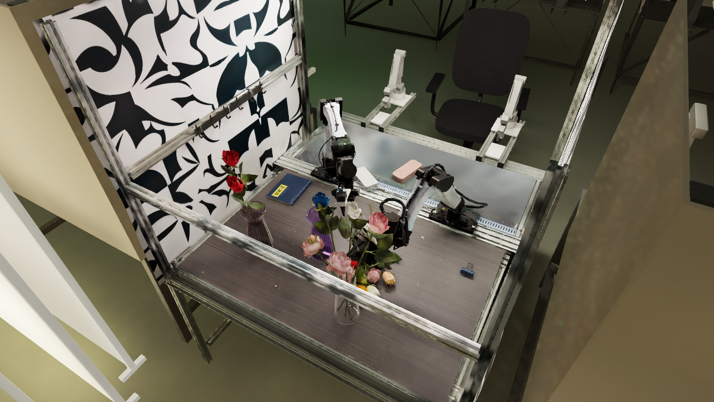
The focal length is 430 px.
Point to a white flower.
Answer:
[360,224]

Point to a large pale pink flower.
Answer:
(338, 259)

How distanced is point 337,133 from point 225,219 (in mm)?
658

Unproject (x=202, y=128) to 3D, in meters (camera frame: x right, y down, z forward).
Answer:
(-0.577, -0.269, 1.607)

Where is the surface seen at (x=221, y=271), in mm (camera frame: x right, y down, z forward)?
(-523, 271, 1666)

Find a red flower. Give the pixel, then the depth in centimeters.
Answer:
(239, 183), 136.7 centimeters

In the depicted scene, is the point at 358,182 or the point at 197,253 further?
the point at 358,182

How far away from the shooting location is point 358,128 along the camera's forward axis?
240.6cm

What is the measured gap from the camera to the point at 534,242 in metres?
0.71

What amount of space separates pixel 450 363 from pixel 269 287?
2.277ft

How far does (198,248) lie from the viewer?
1752mm

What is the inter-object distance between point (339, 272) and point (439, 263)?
1.894 feet

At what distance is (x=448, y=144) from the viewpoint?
7.560 ft

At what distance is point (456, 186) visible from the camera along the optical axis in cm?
203.7

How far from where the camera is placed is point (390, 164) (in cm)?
215.9

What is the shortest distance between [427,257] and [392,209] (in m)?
0.30

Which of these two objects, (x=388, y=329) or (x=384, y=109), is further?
(x=384, y=109)

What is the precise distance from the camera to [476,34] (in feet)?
9.60

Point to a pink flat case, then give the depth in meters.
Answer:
[404,172], 2.068 meters

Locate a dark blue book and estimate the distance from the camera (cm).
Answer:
(288, 191), 199.8 cm

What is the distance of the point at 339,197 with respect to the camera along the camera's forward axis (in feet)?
5.05

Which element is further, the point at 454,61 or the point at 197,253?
the point at 454,61
